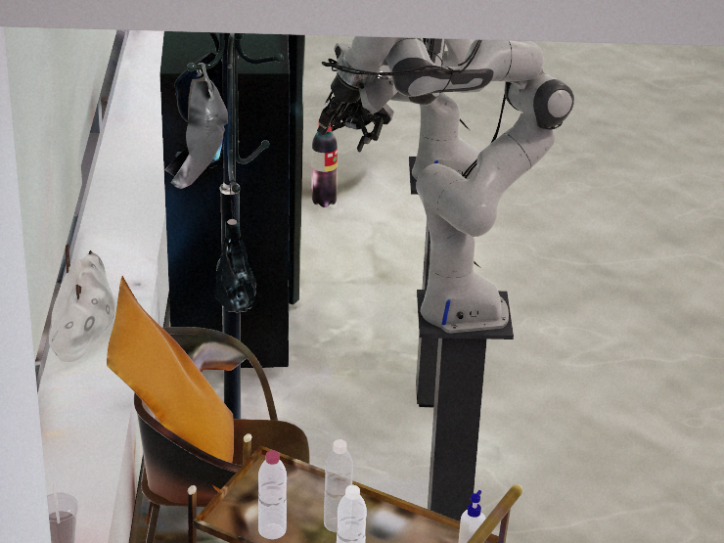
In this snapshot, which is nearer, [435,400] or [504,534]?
[504,534]

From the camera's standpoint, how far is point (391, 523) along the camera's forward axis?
385.0 cm

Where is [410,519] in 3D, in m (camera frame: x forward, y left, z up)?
(3.866, -0.111, -0.567)

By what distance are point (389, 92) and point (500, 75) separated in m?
0.27

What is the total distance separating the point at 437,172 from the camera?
412.0 cm

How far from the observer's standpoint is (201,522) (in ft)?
12.49

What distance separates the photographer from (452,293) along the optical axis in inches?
165.24

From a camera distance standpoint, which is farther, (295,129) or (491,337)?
(295,129)

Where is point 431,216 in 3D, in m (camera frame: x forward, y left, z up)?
(4.140, -0.172, 0.135)

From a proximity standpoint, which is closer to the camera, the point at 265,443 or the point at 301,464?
the point at 301,464

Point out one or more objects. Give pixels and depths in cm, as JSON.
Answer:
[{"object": "grey cloth", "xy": [202, 102], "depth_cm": 416.1}, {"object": "water bottle", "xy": [350, 536], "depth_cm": 363.8}, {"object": "white patterned bag", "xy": [81, 323], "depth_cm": 467.9}, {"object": "orange cloth", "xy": [180, 401], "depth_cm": 418.0}, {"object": "dark soda bottle", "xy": [323, 163], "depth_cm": 409.5}, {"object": "maroon capped bottle", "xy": [267, 525], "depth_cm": 376.7}]

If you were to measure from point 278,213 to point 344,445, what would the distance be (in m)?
1.50

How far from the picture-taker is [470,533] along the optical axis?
3711mm

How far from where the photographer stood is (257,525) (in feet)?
12.57

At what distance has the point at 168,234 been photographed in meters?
5.10

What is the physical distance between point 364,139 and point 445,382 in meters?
0.67

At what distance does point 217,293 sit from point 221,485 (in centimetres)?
55.9

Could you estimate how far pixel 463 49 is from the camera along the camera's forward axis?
462.6cm
